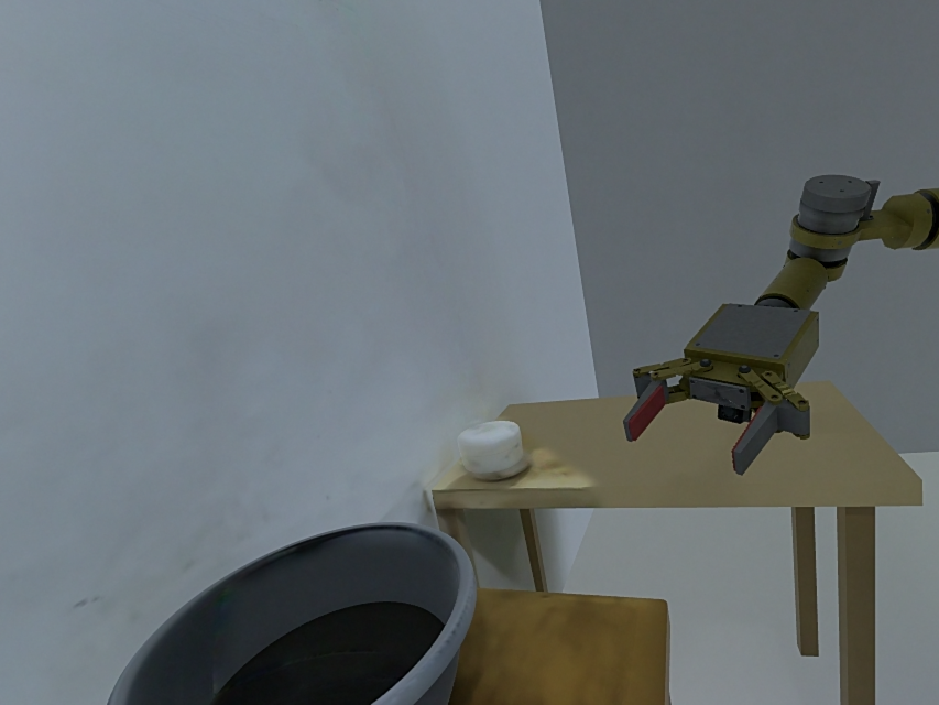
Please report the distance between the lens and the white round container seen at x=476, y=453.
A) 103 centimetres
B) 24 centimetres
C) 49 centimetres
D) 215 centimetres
A

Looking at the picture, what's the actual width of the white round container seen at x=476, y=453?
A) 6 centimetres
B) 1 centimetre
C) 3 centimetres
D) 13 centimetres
D

